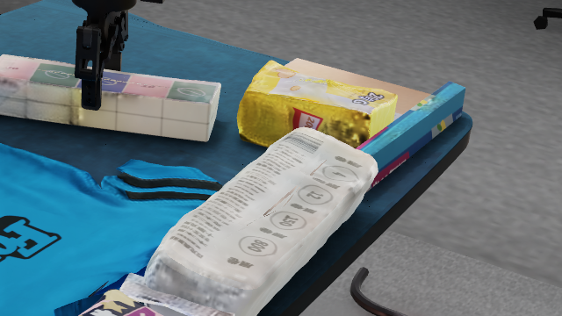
closest to lens, point [295, 89] or point [221, 291]	point [221, 291]
direct distance point [177, 226]–the long box at [441, 111] (metres)	0.52
lens-to-long box at [441, 111] distance (metres)	1.38
distance camera to point [177, 226] (metres)	0.96
Euclidean point [455, 92]–point [253, 89] (metres)	0.28
